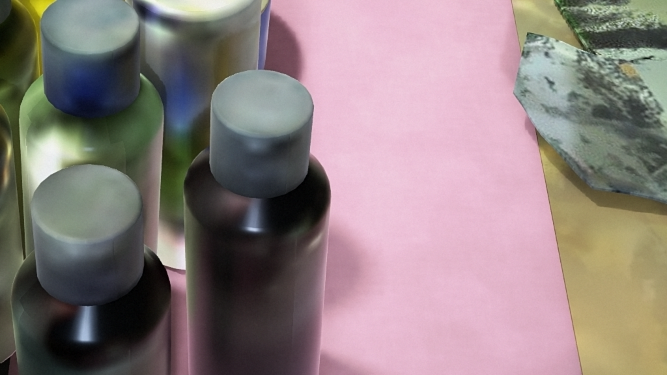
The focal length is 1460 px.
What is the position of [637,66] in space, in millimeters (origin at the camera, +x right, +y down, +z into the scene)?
(96, -38, 459)

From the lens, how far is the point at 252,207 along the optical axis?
0.31 meters

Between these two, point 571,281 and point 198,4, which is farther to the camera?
point 571,281

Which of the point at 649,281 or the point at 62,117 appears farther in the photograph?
the point at 649,281

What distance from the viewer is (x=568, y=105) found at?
438 millimetres

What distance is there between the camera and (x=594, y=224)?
0.42 metres

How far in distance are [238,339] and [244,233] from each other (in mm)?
36

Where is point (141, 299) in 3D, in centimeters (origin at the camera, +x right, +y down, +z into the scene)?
(-3.8, 2.2, 28.8)

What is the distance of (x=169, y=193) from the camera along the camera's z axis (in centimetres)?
37.2

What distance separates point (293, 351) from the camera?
0.34 m

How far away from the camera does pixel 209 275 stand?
32.2 centimetres

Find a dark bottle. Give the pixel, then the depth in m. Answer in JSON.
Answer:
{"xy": [64, 301], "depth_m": 0.283}

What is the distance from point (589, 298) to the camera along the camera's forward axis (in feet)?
1.31

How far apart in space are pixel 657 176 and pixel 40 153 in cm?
19.0

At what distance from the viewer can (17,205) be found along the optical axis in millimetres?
339

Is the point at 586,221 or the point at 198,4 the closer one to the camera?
the point at 198,4

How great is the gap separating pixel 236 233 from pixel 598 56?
7.50 inches
